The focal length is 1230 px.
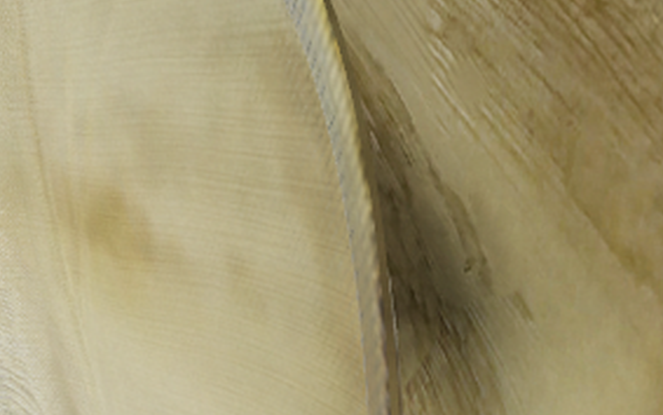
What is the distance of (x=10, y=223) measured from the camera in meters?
0.384

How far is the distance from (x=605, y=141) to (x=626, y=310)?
39 millimetres

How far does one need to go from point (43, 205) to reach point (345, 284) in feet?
0.540

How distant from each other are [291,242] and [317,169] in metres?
0.022

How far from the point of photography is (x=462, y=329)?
0.335m

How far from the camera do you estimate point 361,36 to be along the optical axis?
1.125 feet

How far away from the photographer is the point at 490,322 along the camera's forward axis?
1.065 feet

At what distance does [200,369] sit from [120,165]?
5.6 cm

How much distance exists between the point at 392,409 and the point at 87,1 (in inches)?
6.38

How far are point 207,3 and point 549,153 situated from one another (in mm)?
92

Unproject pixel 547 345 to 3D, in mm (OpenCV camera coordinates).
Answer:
(54, 35, 306)

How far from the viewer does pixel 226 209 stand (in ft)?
0.891

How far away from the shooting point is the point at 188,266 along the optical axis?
29.7 cm

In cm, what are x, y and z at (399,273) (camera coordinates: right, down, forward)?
(2.0, 1.9, 35.5)

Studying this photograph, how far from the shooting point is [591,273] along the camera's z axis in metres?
0.288

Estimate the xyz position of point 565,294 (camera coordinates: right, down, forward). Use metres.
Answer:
(0.057, 0.021, 0.297)

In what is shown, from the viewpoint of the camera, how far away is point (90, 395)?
375 millimetres

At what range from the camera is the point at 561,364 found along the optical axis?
11.91 inches
